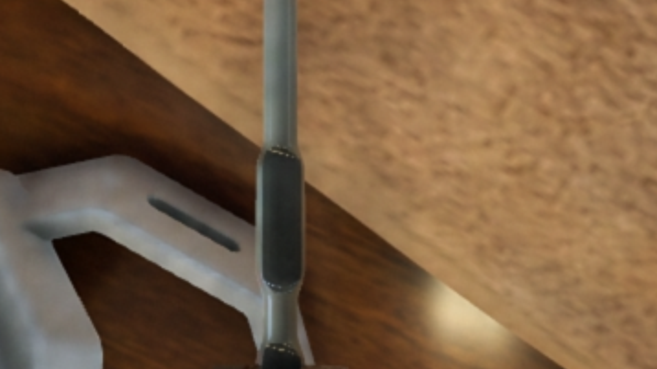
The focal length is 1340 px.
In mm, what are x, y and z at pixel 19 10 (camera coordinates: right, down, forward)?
(-63, -35, 269)

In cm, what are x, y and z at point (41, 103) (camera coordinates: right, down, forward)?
(-6.0, -1.7, 27.7)

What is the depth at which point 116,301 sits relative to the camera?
11.63 inches

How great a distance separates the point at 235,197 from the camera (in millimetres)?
283

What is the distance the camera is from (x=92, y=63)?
0.272 m

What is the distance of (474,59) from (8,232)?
0.313 ft

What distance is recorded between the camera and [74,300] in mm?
247

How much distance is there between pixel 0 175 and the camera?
0.268 metres

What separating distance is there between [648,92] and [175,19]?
9.4 centimetres

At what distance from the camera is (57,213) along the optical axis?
0.841 ft

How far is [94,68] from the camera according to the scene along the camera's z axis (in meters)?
0.273

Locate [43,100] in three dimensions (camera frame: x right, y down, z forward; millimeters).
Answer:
(-59, -17, 276)

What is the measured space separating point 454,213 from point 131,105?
0.070m

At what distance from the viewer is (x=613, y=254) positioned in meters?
0.277

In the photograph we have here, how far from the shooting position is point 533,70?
259 mm

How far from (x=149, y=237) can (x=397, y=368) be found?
7.1 centimetres
